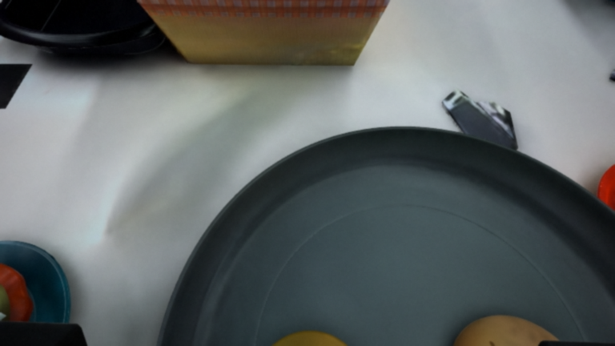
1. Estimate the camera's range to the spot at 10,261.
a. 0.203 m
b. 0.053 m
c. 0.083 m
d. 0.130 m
a. 0.203 m
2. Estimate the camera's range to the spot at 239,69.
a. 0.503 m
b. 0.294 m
b. 0.294 m
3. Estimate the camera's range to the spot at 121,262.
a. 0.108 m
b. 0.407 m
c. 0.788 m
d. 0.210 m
d. 0.210 m
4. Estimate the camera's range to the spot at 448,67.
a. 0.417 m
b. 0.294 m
b. 0.294 m
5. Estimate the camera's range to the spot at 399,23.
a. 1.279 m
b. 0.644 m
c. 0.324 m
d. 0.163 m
c. 0.324 m
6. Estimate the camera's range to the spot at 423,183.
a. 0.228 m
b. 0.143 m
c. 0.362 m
a. 0.228 m
